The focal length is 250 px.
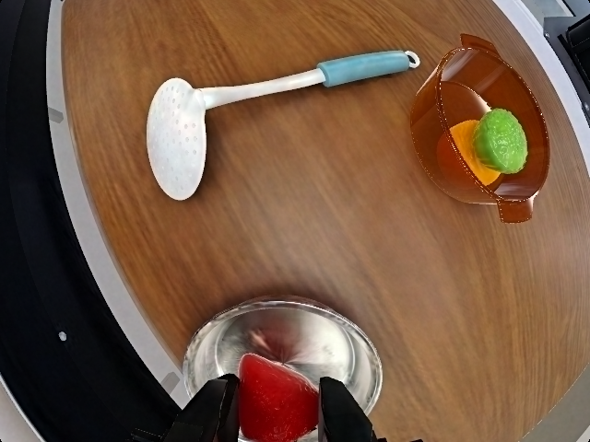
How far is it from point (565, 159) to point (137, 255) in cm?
33.7

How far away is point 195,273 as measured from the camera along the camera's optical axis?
0.127 metres

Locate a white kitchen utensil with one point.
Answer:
(184, 157)

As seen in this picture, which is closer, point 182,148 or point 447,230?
point 182,148

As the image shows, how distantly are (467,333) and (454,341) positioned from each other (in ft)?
0.038

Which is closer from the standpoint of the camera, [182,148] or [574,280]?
[182,148]

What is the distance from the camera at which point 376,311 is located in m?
0.127

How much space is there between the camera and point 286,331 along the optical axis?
0.126m

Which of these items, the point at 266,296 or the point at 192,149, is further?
the point at 266,296

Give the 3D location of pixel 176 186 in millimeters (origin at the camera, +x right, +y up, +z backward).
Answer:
(-56, 16, -110)

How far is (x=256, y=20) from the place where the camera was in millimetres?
125

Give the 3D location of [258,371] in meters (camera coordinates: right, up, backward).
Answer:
(-0.015, -0.063, -0.091)

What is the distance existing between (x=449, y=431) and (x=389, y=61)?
0.888 ft

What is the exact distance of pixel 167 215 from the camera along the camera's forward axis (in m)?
0.126

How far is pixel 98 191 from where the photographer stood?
126mm

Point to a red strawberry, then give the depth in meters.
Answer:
[281, 401], 0.080 meters

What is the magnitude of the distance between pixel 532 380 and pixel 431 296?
7.14 inches

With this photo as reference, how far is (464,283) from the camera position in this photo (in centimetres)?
12.6

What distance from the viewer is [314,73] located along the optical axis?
0.109m
